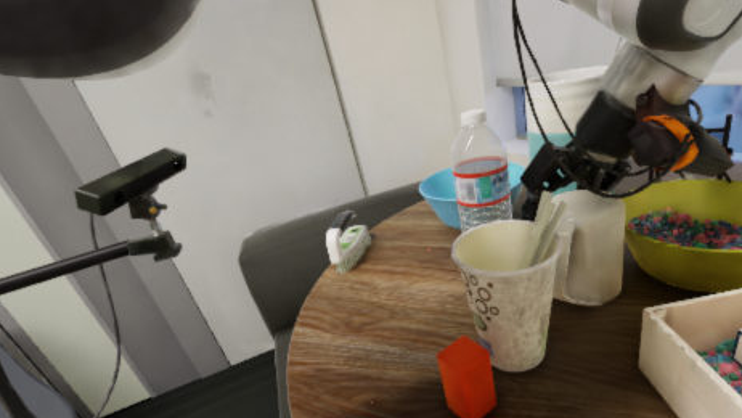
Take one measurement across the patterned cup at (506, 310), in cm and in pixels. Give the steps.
Real size ≈ 13.4 cm
Edge pixels: (506, 220), (506, 370)
Size in the image = 370 - 220 = 150 px
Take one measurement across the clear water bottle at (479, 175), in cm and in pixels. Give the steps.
Real size ≈ 6.2 cm
Edge pixels: (453, 179), (508, 171)
Size in the image = sqrt((508 - 453)^2 + (179 - 171)^2) = 56 px
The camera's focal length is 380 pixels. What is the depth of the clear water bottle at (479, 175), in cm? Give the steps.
Distance from the camera = focal length * real size / size in the image = 380 * 6.2 / 56 = 42.1 cm
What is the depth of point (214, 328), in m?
1.943
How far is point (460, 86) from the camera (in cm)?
187.5
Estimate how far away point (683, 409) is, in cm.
26.7
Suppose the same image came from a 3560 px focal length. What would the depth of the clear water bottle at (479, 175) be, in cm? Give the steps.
Distance from the camera = focal length * real size / size in the image = 3560 * 6.2 / 56 = 394.1 cm
